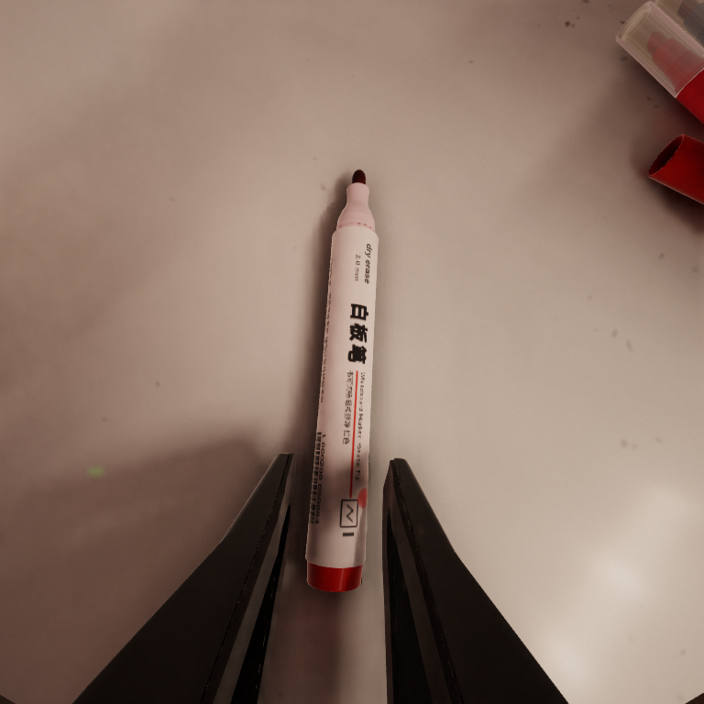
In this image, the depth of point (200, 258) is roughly 13.3 cm.
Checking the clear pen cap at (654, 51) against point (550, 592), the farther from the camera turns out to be the clear pen cap at (654, 51).
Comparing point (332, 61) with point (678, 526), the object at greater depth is point (332, 61).
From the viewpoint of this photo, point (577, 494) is 11.9 cm away.
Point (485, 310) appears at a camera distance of 13.3 cm.
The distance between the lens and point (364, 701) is 10.4 cm.
